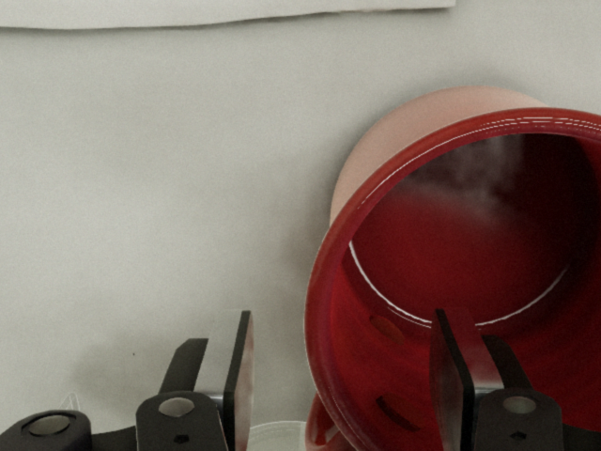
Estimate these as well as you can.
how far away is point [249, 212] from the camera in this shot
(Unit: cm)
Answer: I'd estimate 24.8 cm.
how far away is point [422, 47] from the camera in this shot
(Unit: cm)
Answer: I'd estimate 23.2 cm.
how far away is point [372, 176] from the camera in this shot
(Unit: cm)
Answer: I'd estimate 16.2 cm.
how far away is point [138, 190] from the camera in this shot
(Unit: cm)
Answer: I'd estimate 24.7 cm.
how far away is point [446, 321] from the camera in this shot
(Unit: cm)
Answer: I'd estimate 15.8 cm.
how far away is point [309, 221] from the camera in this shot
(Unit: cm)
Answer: I'd estimate 24.9 cm.
